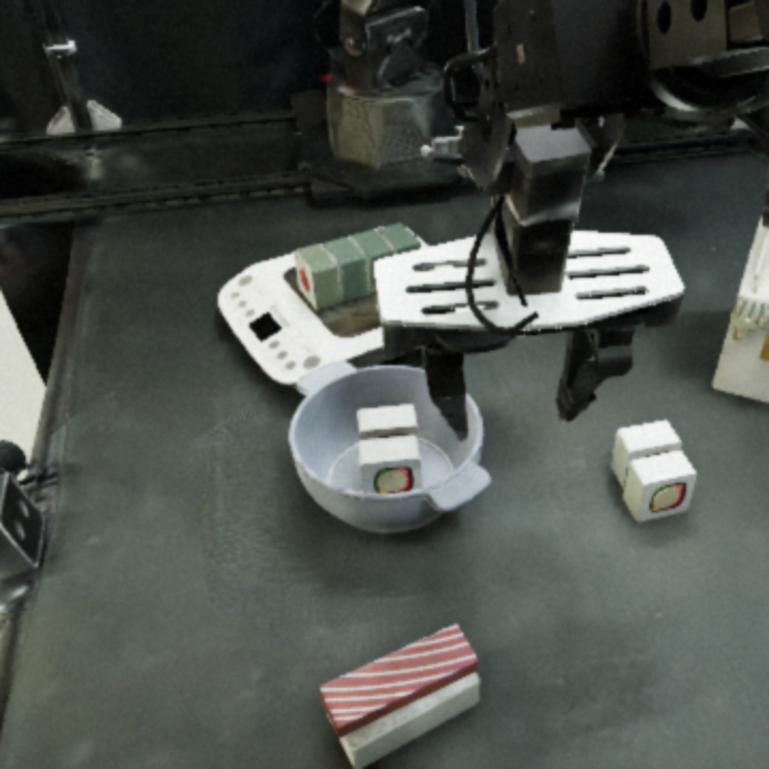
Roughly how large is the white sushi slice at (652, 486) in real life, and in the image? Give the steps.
Actual size ≈ 4.7 cm
Edges: (623, 493), (695, 478)
Size in pixels = √((695 − 623)² + (493 − 478)²) = 74 px
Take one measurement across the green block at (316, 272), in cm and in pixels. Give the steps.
Actual size ≈ 4.8 cm
Edges: (310, 246), (326, 307)
Size in pixels = √((326 − 310)² + (307 − 246)²) = 63 px
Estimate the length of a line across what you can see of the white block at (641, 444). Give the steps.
Actual size ≈ 4.8 cm
Edges: (611, 464), (670, 426)
Size in pixels = √((670 − 611)² + (464 − 426)²) = 70 px
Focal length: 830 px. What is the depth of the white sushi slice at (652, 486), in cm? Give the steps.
Distance = focal length × actual size / size in pixels = 830 × 4.7 / 74 = 52.7 cm
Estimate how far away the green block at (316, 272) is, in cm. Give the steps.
Distance = focal length × actual size / size in pixels = 830 × 4.8 / 63 = 63.2 cm
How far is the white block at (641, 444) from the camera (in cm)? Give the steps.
Distance = focal length × actual size / size in pixels = 830 × 4.8 / 70 = 56.9 cm
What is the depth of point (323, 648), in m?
0.458
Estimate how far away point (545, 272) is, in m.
0.389
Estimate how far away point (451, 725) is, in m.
0.426
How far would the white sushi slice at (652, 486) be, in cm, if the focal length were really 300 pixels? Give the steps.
Distance = focal length × actual size / size in pixels = 300 × 4.7 / 74 = 19.1 cm
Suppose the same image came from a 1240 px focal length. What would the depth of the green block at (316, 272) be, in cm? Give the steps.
Distance = focal length × actual size / size in pixels = 1240 × 4.8 / 63 = 94.5 cm
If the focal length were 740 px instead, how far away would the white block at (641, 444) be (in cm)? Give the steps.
Distance = focal length × actual size / size in pixels = 740 × 4.8 / 70 = 50.7 cm
